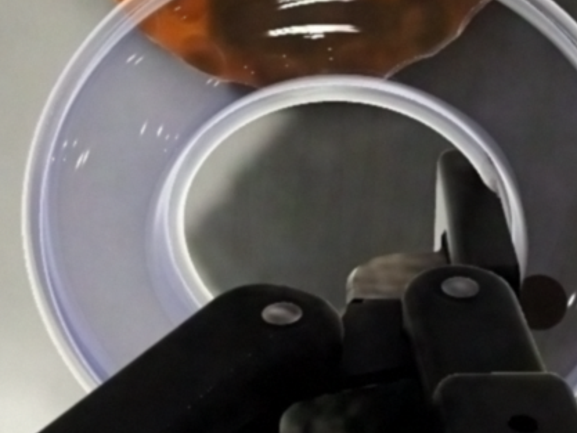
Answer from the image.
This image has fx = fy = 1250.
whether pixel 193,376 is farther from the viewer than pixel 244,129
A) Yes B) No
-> B
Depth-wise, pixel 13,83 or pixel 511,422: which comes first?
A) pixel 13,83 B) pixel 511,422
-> B
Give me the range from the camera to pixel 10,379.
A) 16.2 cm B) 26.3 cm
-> B
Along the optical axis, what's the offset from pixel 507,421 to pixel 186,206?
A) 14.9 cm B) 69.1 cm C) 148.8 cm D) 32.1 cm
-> A
